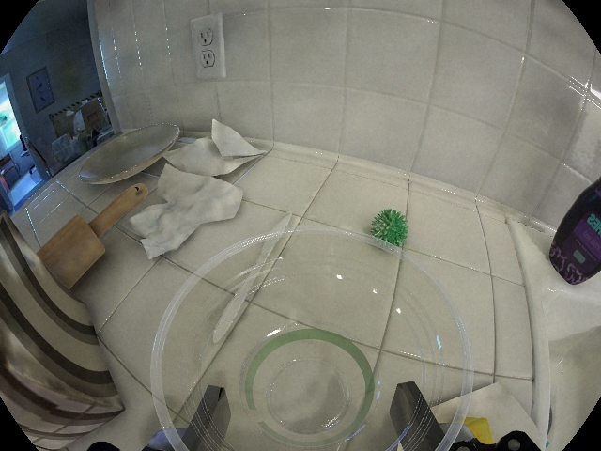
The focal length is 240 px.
[request] Tell which is farther away: the grey-green plate at pixel column 124, row 158 or the wooden rolling pin at pixel column 81, row 243.
[reply] grey-green plate
[request] From the camera, how far is point column 486, row 380 in millimetres? Number only.
[reply] 122
[request] What's the camera's distance to point column 478, row 294 in millimetres? Number only.
[reply] 181
[request] How far back from the lens is the green spiky ball at pixel column 383, row 229 in millimetres? Number only.
[reply] 214
[request] How far into the scene is the crumpled white napkin at pixel column 192, row 193, counting from the camera in millimetres? Number only.
[reply] 273
[request] Pick the farther one: point column 379, row 206 or point column 63, row 240.
[reply] point column 379, row 206
